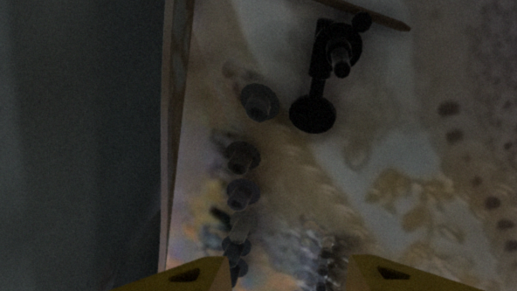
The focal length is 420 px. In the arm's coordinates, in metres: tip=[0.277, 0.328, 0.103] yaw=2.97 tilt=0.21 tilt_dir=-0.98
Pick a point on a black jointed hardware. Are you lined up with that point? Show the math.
Black jointed hardware: pixel (342, 38)
Where the gripper would land: (319, 136)
Gap right in the picture ~ 0.009 m
Gap up in the picture ~ 0.042 m
Picture right, in the arm's axes = (cos(yaw), sin(yaw)) = (cos(2.97), sin(2.97)) = (-0.985, 0.171)
Picture up, in the arm's axes = (-sin(yaw), cos(yaw)) = (-0.171, -0.985)
Move = gap right * picture right + gap up * picture up = 0.009 * (-0.985, 0.171) + 0.042 * (-0.171, -0.985) = (-0.016, -0.040) m
Target = tip + move = (0.277, 0.328) + (-0.016, -0.040) = (0.261, 0.288) m
Length of the move = sqrt((-0.016)**2 + (-0.040)**2) = 0.043 m
Lined up (within 0.02 m)? 0.043 >= 0.02, so no
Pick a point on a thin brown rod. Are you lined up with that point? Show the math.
Thin brown rod: pixel (334, 2)
Where the gripper would land: (319, 136)
Gap right in the picture ~ 0.005 m
Gap up in the picture ~ 0.054 m
Picture right, in the arm's axes = (cos(yaw), sin(yaw)) = (cos(2.97), sin(2.97)) = (-0.985, 0.171)
Picture up, in the arm's axes = (-sin(yaw), cos(yaw)) = (-0.171, -0.985)
Move = gap right * picture right + gap up * picture up = 0.005 * (-0.985, 0.171) + 0.054 * (-0.171, -0.985) = (-0.014, -0.052) m
Target = tip + move = (0.277, 0.328) + (-0.014, -0.052) = (0.263, 0.276) m
Length of the move = sqrt((-0.014)**2 + (-0.052)**2) = 0.054 m
Lined up (within 0.02 m)? 0.054 >= 0.02, so no
